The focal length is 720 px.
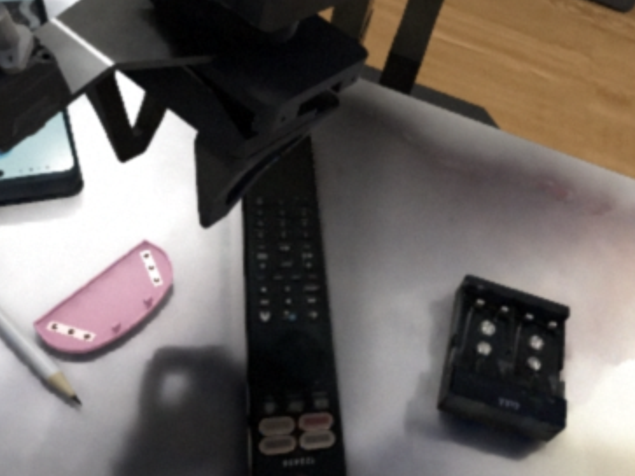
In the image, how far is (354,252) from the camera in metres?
0.442

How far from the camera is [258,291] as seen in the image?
1.313 feet

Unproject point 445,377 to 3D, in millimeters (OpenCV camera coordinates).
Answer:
(71, 75, 396)

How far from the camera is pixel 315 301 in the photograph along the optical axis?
40.2cm

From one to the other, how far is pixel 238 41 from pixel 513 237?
0.275m

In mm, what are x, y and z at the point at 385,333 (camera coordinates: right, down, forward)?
(41, 54, 417)

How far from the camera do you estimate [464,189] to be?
0.483 meters

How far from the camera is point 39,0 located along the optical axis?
487 millimetres

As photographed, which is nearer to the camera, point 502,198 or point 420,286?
point 420,286

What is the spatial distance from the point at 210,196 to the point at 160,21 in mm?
76

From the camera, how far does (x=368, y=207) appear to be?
1.516ft

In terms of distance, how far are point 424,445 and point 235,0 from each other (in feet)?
0.835

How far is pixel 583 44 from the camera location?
2052 millimetres

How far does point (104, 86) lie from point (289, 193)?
159mm

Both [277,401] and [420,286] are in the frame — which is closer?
[277,401]

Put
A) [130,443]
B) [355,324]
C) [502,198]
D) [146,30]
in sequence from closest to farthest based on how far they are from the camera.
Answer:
[146,30] → [130,443] → [355,324] → [502,198]

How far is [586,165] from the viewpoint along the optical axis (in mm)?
514
